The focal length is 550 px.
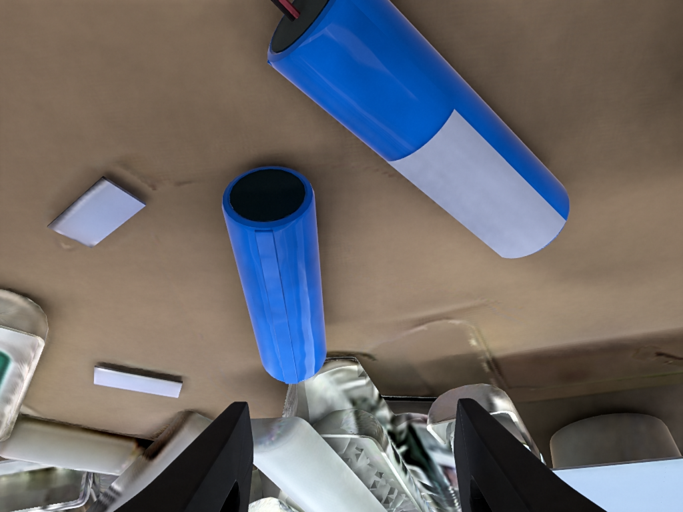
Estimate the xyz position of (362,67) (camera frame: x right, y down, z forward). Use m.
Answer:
(0.004, -0.032, 0.093)

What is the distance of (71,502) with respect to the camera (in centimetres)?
25.9

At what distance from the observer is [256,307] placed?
0.493ft

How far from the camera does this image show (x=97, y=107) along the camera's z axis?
0.126 m

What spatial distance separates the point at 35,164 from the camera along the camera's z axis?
0.139 meters

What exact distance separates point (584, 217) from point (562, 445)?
0.142 meters

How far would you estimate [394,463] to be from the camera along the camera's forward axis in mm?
201

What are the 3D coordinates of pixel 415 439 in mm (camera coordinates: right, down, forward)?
(29, 72, 217)

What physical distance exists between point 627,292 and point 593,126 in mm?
73

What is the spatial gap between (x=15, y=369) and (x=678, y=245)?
0.235 metres

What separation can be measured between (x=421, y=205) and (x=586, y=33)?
0.056m

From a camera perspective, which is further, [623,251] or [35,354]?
[35,354]

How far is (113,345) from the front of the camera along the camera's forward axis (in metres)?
0.205

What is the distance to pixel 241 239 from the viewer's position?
0.129 m

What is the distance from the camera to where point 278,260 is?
0.132m

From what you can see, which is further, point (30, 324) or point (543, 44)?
point (30, 324)

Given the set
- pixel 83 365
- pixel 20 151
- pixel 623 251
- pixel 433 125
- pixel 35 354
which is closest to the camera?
pixel 433 125
